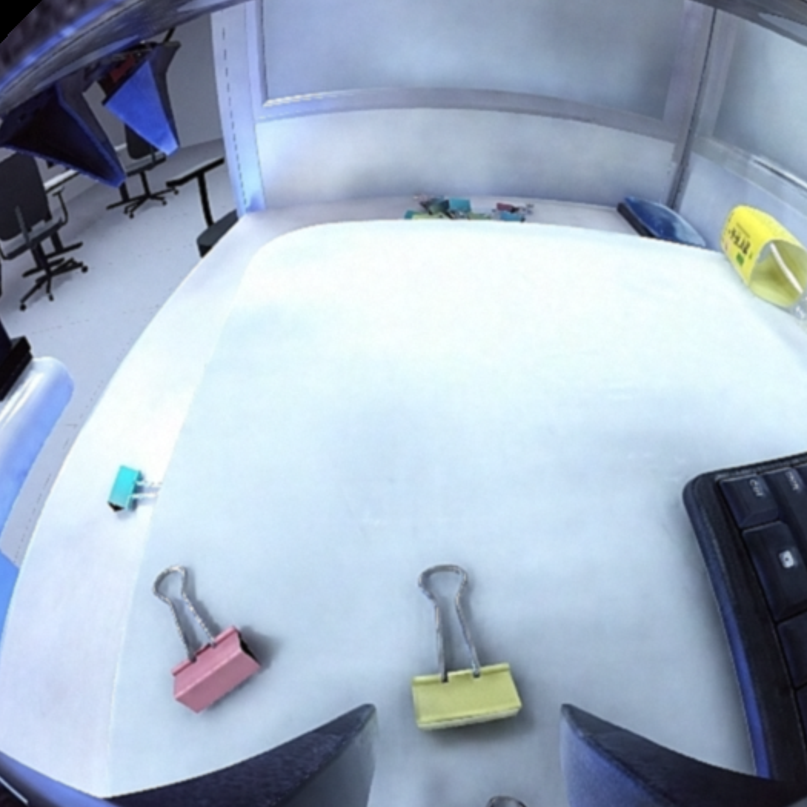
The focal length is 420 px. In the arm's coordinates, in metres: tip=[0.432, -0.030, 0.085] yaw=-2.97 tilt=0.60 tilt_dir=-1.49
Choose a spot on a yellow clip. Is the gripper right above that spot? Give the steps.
Yellow clip: at (446, 704)
Where the gripper would land: (457, 732)
Offset right in the image ~ -0.003 m
Offset up in the image ~ 0.008 m
Image right, in the arm's axes = (cos(yaw), sin(yaw)) = (cos(-2.97), sin(-2.97)) = (-0.985, -0.171)
Image up, in the arm's axes = (-sin(yaw), cos(yaw)) = (0.171, -0.985)
Move = offset right * image right + offset up * image up = -0.003 * (-0.985, -0.171) + 0.008 * (0.171, -0.985) = (0.004, -0.007) m
Target = tip + move = (0.432, -0.030) + (0.004, -0.007) = (0.436, -0.037) m
Distance to move = sqrt(0.004**2 + (-0.007)**2) = 0.008 m
Lined up (within 0.02 m)? 0.008 < 0.02, so yes
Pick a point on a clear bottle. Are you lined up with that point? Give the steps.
Clear bottle: at (778, 282)
Where the gripper would land: (457, 732)
Offset right in the image ~ 0.234 m
Offset up in the image ~ 0.237 m
Image right, in the arm's axes = (cos(yaw), sin(yaw)) = (cos(-2.97), sin(-2.97)) = (-0.985, -0.171)
Image up, in the arm's axes = (-sin(yaw), cos(yaw)) = (0.171, -0.985)
Move = offset right * image right + offset up * image up = 0.234 * (-0.985, -0.171) + 0.237 * (0.171, -0.985) = (-0.190, -0.273) m
Target = tip + move = (0.432, -0.030) + (-0.190, -0.273) = (0.242, -0.303) m
Distance to move = sqrt((-0.190)**2 + (-0.273)**2) = 0.333 m
Lined up (within 0.02 m)? 0.333 >= 0.02, so no
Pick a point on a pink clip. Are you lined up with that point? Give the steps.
Pink clip: at (222, 660)
Where the gripper would land: (457, 732)
Offset right in the image ~ -0.063 m
Offset up in the image ~ 0.012 m
Image right, in the arm's axes = (cos(yaw), sin(yaw)) = (cos(-2.97), sin(-2.97)) = (-0.985, -0.171)
Image up, in the arm's axes = (-sin(yaw), cos(yaw)) = (0.171, -0.985)
Move = offset right * image right + offset up * image up = -0.063 * (-0.985, -0.171) + 0.012 * (0.171, -0.985) = (0.064, -0.001) m
Target = tip + move = (0.432, -0.030) + (0.064, -0.001) = (0.496, -0.031) m
Distance to move = sqrt(0.064**2 + (-0.001)**2) = 0.064 m
Lined up (within 0.02 m)? 0.064 >= 0.02, so no
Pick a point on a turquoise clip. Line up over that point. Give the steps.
Turquoise clip: at (120, 486)
Where the gripper would land: (457, 732)
Offset right in the image ~ -0.192 m
Offset up in the image ~ 0.099 m
Image right, in the arm's axes = (cos(yaw), sin(yaw)) = (cos(-2.97), sin(-2.97)) = (-0.985, -0.171)
Image up, in the arm's axes = (-sin(yaw), cos(yaw)) = (0.171, -0.985)
Move = offset right * image right + offset up * image up = -0.192 * (-0.985, -0.171) + 0.099 * (0.171, -0.985) = (0.206, -0.065) m
Target = tip + move = (0.432, -0.030) + (0.206, -0.065) = (0.638, -0.095) m
Distance to move = sqrt(0.206**2 + (-0.065)**2) = 0.216 m
Lined up before moving (within 0.02 m)? 0.216 >= 0.02, so no
